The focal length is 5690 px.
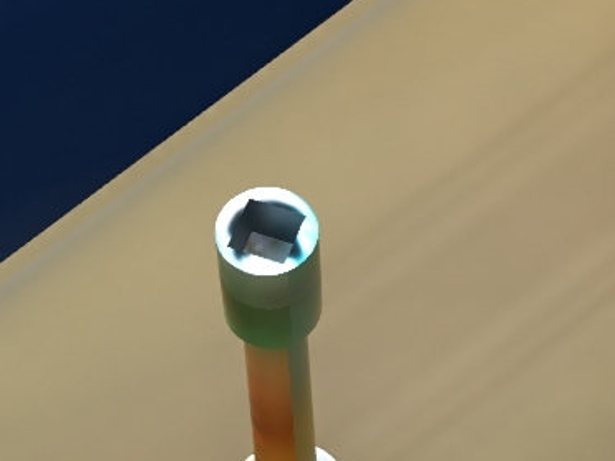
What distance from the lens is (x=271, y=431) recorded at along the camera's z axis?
4.013 ft

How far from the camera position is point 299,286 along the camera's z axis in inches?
45.99

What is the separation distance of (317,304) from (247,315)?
0.62 inches

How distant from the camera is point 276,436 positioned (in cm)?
122.4

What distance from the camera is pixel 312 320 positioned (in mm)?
1184

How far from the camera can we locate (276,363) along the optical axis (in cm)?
119.8

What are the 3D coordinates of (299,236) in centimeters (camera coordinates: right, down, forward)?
(-0.2, 0.1, 116.5)

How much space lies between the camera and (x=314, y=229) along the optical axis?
3.824 feet

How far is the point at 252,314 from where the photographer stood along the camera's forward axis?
1.175m

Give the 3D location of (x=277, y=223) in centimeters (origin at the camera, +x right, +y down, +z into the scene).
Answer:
(-0.6, -0.2, 117.5)

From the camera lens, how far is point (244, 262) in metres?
1.162

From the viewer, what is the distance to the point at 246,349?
1.200 metres

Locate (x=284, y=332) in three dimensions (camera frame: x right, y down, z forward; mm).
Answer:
(-5, 21, 1181)
